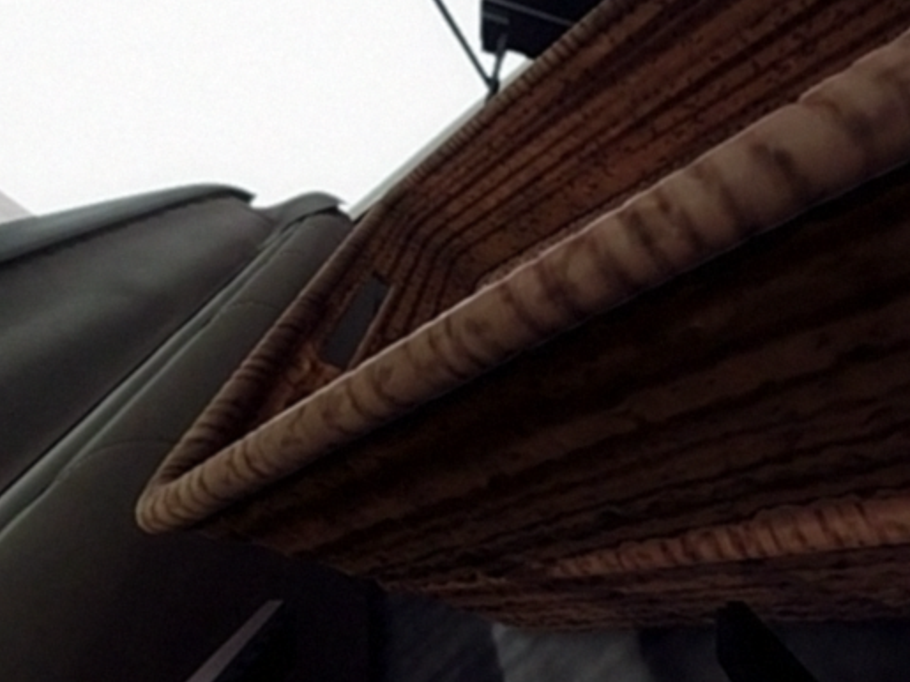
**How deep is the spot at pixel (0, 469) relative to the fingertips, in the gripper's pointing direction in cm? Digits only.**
14.9

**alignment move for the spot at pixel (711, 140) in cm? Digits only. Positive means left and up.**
-14.8, 21.3

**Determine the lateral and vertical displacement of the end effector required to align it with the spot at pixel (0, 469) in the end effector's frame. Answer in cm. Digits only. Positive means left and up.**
30.0, -1.2

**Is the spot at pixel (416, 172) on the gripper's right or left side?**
left

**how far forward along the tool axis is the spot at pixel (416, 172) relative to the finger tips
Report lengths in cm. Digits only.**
24.3

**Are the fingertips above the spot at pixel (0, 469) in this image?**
no

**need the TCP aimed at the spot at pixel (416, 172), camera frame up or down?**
up

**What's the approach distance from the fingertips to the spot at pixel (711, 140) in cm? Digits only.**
21.1

